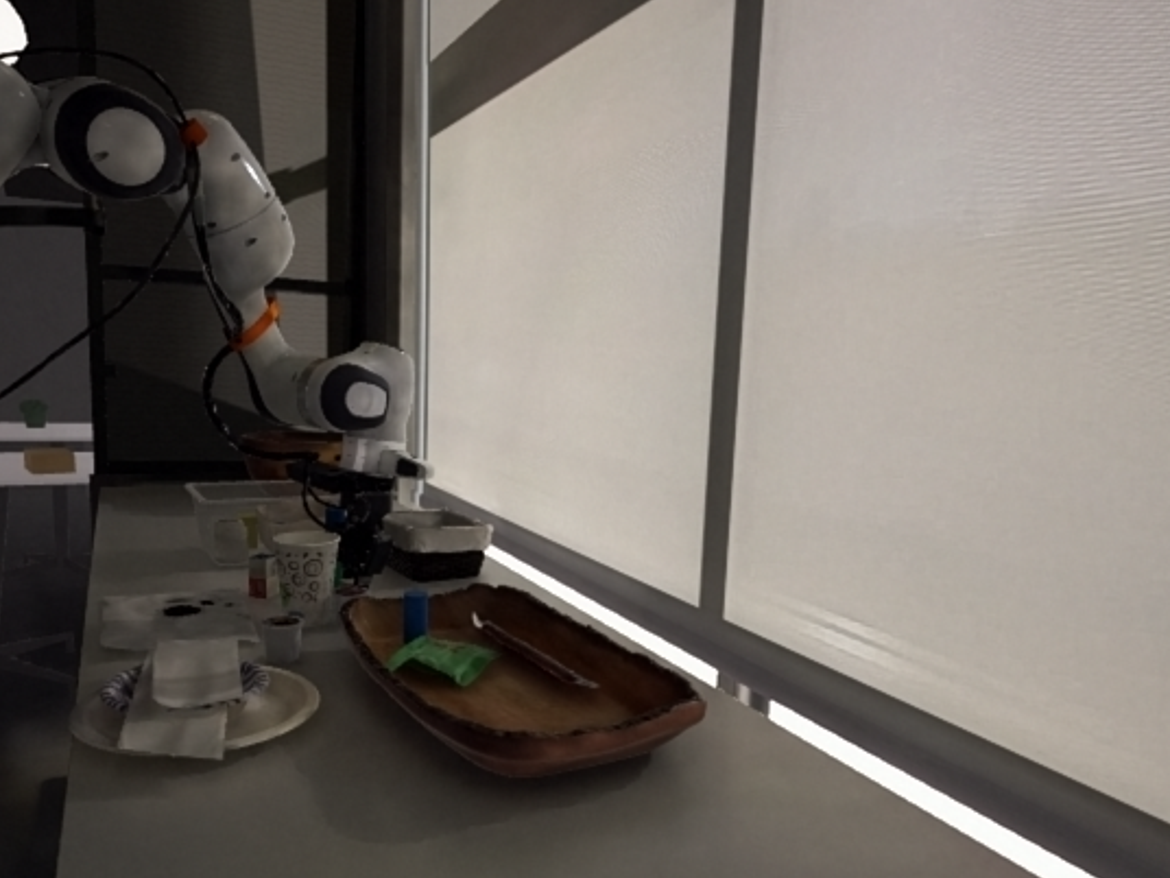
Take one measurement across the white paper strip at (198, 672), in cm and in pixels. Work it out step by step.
Actual size ~ 8.0 cm
Opposite edges: (152, 672), (239, 672)
Size in pixels = 239 - 152 = 87 px
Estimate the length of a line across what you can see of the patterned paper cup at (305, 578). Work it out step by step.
Actual size ~ 6.8 cm
Opposite edges: (279, 578), (333, 578)
Size in pixels = 333 - 279 = 54 px
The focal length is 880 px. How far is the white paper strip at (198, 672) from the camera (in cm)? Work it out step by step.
Depth = focal length * actual size / size in pixels = 880 * 8.0 / 87 = 80.9 cm
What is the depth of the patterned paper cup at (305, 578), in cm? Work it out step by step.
Depth = focal length * actual size / size in pixels = 880 * 6.8 / 54 = 110.8 cm
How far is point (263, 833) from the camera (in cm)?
66.5
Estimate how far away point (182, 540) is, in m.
1.639
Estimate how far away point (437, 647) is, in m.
0.980
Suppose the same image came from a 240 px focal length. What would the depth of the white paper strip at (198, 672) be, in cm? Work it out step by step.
Depth = focal length * actual size / size in pixels = 240 * 8.0 / 87 = 22.1 cm
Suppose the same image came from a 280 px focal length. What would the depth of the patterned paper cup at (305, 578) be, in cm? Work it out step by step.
Depth = focal length * actual size / size in pixels = 280 * 6.8 / 54 = 35.3 cm
